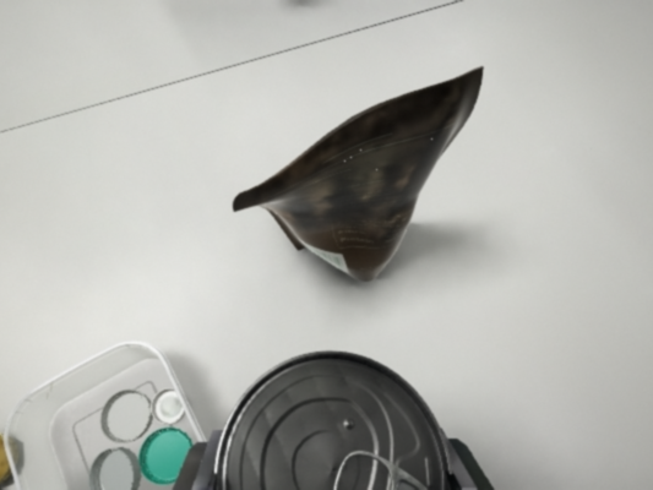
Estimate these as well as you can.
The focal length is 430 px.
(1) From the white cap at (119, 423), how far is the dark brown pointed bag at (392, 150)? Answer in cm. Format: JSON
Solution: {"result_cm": 30.1}
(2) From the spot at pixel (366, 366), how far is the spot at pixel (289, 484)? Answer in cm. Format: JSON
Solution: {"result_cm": 4.5}
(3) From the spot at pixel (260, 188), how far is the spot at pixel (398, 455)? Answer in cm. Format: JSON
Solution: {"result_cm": 15.3}
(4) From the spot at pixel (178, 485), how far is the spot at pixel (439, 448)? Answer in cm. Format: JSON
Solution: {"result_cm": 8.4}
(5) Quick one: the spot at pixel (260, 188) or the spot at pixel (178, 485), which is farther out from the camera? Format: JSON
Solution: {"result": "spot at pixel (260, 188)"}
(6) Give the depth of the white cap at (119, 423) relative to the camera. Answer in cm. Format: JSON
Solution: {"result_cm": 34.4}
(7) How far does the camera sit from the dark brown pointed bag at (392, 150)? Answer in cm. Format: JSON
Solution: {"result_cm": 26.0}
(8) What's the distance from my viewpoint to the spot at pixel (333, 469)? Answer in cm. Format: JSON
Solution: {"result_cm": 14.1}
